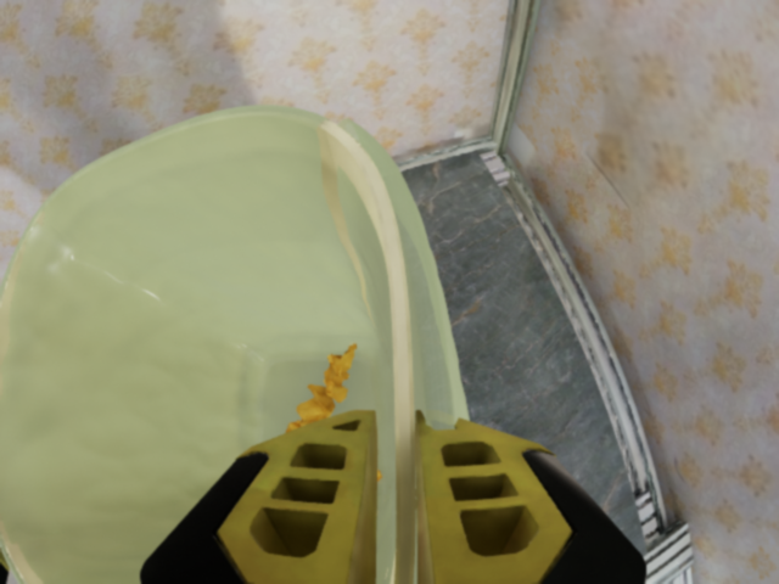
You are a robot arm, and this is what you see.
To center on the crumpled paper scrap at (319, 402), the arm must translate left.
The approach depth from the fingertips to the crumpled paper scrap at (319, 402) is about 194 millimeters.
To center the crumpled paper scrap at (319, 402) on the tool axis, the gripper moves 79 millimeters left and 172 millimeters down.
